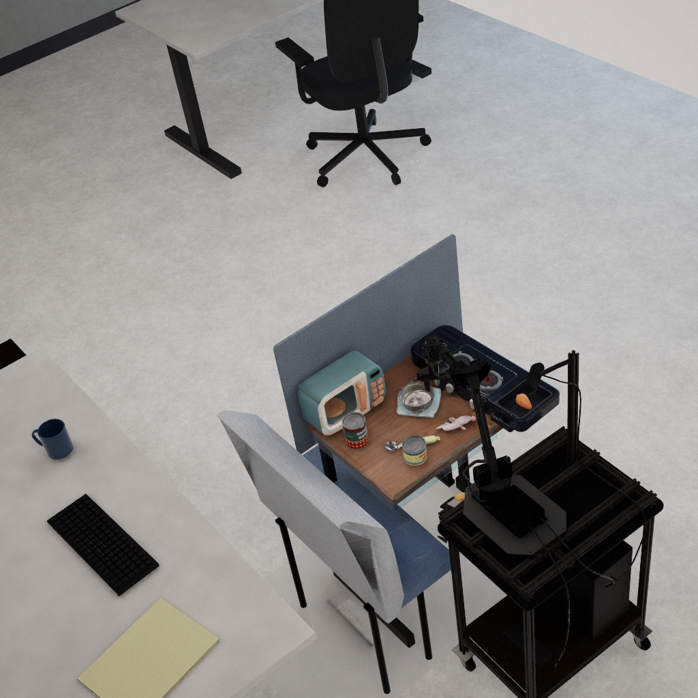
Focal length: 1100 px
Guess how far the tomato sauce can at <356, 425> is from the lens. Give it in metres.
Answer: roughly 3.03 m
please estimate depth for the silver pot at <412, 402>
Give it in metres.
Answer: roughly 3.16 m
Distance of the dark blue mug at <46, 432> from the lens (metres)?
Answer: roughly 3.21 m
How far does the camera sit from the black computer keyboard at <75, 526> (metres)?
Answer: roughly 2.98 m
